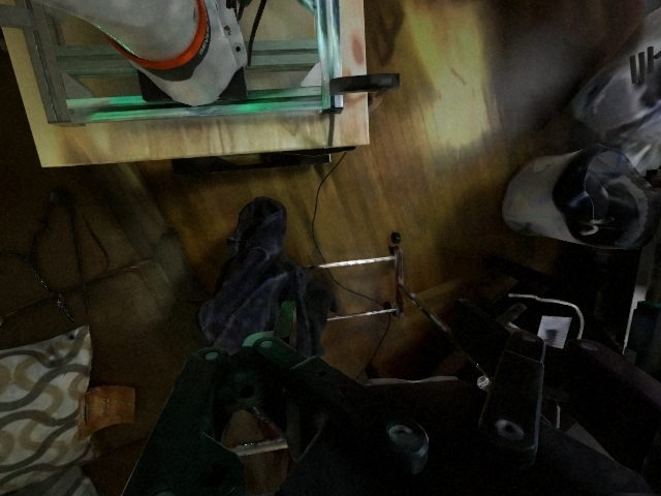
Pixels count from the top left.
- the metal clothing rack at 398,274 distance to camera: 131.8 cm
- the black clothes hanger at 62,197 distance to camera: 76.5 cm
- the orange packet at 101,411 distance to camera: 87.3 cm
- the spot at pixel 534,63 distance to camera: 131.3 cm
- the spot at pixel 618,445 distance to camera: 9.0 cm
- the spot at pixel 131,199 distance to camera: 101.0 cm
